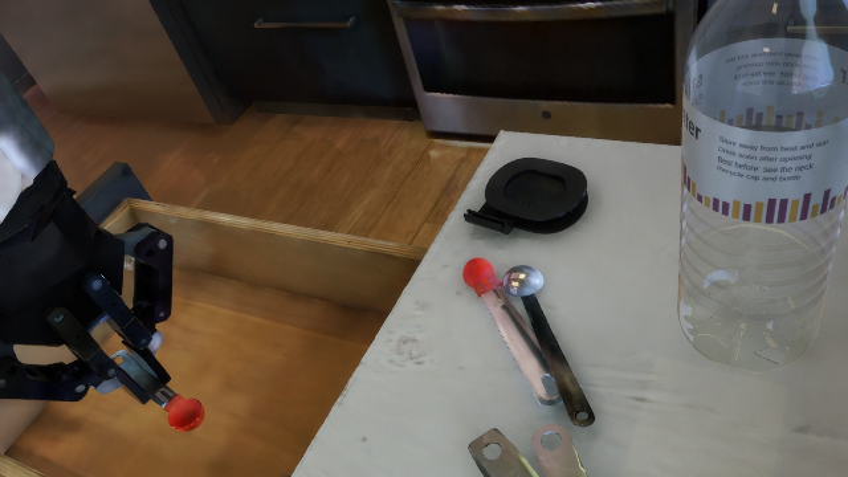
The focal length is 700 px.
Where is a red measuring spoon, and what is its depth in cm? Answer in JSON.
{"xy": [187, 410], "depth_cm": 44.5}
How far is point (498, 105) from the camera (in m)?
1.843
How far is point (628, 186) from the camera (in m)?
0.435
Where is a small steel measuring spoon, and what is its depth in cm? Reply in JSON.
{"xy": [559, 367], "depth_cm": 34.3}
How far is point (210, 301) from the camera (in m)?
0.685
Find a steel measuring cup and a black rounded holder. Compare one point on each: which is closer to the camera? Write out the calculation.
Steel measuring cup: pixel (567, 457), depth: about 28.7 cm
Black rounded holder: pixel (525, 204), depth: about 42.4 cm
Compare the depths: 28.7 < 42.4
Closer to the camera: steel measuring cup
